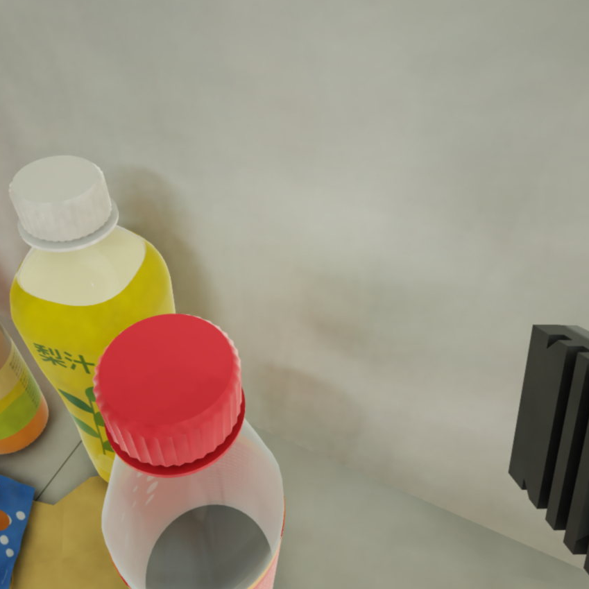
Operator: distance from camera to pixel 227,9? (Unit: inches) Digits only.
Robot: 5.8
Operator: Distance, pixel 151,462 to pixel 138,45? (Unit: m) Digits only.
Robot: 0.141
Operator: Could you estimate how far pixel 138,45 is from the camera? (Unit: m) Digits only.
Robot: 0.169
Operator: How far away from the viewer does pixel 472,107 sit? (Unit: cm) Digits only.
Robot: 14.1
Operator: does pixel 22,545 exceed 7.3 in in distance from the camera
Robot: yes
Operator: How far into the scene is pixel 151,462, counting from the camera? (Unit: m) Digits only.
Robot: 0.100
